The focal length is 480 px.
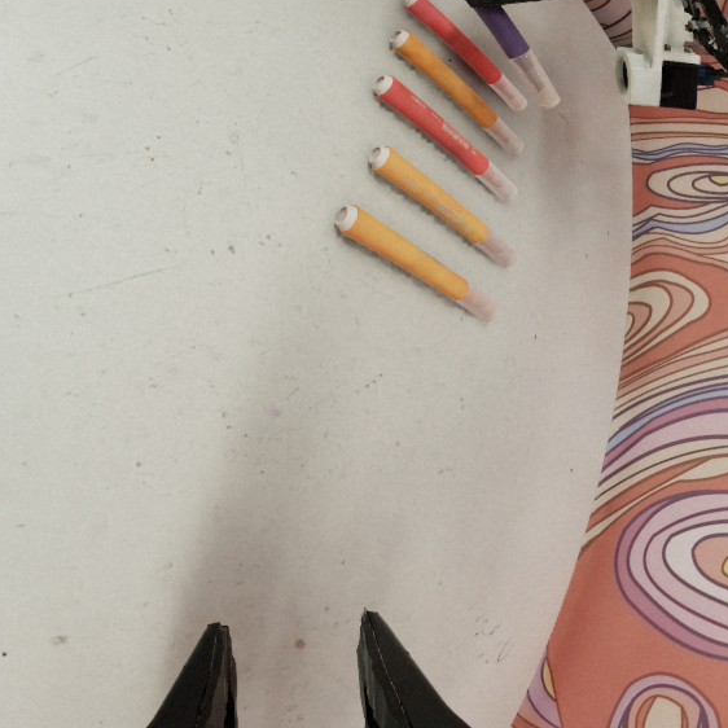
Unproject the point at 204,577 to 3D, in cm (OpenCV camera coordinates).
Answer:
(-7.4, 10.1, 20.2)

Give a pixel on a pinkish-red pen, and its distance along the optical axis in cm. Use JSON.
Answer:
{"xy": [438, 21], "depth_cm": 27.8}

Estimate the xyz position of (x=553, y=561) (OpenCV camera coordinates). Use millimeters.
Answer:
(201, 197, 441)

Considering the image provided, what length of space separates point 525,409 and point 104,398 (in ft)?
1.011

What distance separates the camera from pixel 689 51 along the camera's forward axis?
0.188m

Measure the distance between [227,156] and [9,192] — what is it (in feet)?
0.324

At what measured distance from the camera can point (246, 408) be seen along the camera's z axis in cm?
21.5

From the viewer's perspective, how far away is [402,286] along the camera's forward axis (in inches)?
10.84

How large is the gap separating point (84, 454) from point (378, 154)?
207 mm

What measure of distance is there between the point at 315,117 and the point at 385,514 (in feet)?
0.749

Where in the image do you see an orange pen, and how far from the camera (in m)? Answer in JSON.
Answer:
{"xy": [404, 255], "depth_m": 0.256}

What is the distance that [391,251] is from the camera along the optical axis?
9.90 inches

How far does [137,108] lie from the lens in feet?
0.566

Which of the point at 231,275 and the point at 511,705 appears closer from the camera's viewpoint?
the point at 231,275

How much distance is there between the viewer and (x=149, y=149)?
178 millimetres

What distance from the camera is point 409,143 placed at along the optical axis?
0.277 metres

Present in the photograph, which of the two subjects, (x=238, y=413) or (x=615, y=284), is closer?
(x=238, y=413)

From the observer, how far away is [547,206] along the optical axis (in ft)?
1.276

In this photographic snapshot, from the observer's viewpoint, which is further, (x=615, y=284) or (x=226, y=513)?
(x=615, y=284)
